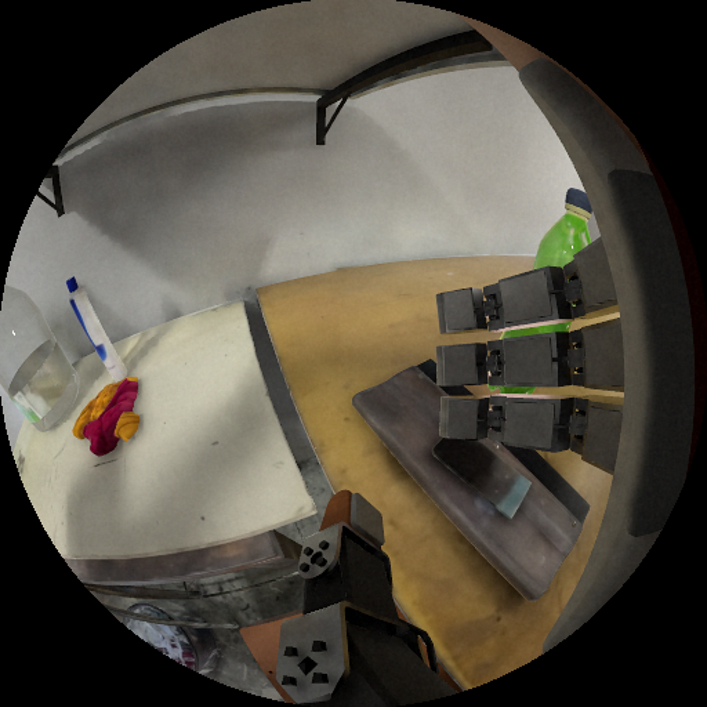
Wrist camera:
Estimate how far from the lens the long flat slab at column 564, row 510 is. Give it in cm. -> 13.9 centimeters
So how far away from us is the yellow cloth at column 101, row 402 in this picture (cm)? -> 22.6 centimeters
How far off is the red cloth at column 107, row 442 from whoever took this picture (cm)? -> 18.8 centimeters
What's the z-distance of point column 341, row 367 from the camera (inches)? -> 12.6 inches
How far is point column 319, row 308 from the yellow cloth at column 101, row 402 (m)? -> 0.416 meters
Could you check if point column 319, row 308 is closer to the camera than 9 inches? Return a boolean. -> false
